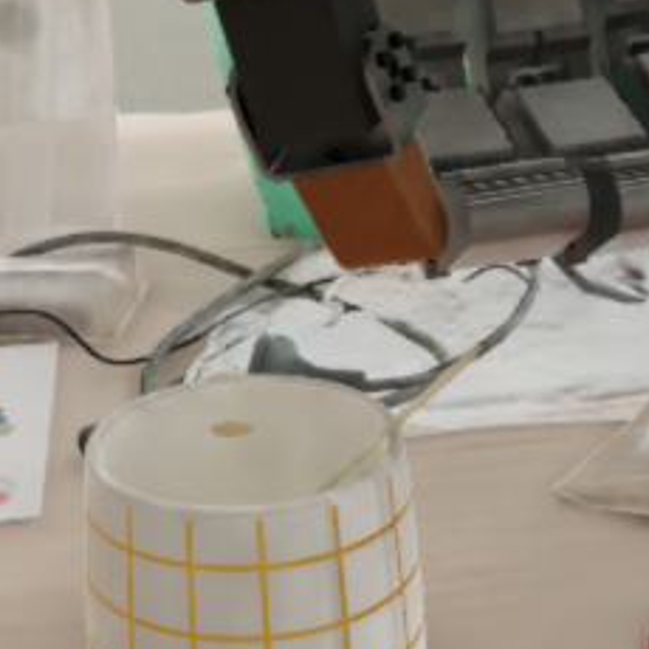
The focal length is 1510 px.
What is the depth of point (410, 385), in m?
0.565
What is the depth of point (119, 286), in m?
0.680
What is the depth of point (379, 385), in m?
0.565
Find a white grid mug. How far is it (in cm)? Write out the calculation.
Location: (235, 636)
Edges: (84, 581), (422, 581)
Size in pixels = 422 - 84 = 338 px
Real size ≈ 8.5 cm
Distance = focal length * real size / size in pixels = 1510 * 8.5 / 338 = 38.0 cm
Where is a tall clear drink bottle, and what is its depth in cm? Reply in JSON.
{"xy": [35, 94], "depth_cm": 73.3}
